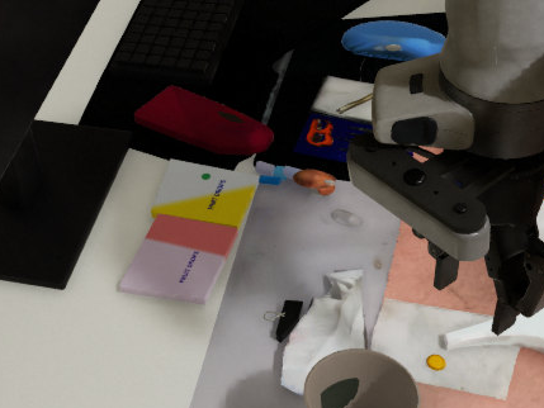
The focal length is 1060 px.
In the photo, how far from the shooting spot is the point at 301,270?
1.09 meters

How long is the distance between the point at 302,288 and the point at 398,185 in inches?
14.97

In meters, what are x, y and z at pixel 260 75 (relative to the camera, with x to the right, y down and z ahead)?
(-0.014, -0.159, 1.317)

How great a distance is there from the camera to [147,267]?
1091 millimetres

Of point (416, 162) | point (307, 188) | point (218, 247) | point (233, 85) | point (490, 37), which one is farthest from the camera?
point (233, 85)

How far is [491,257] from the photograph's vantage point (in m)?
0.79

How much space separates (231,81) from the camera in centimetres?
131.0

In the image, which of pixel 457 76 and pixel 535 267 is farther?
pixel 535 267

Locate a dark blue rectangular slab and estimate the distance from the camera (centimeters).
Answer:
(311,151), 121.1 centimeters

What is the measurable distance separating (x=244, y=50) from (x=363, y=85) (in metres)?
0.17

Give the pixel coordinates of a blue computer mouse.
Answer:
(415, 36)

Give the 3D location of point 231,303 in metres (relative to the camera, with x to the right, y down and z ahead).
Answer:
(-0.041, 0.100, 1.067)

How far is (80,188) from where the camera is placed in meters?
1.17

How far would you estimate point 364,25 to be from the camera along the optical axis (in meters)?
1.35

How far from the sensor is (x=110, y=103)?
129.0 cm

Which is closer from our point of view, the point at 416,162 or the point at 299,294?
the point at 416,162

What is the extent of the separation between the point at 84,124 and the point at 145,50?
13.3cm

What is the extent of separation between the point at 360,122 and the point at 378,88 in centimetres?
50.6

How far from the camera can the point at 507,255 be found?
78.8 cm
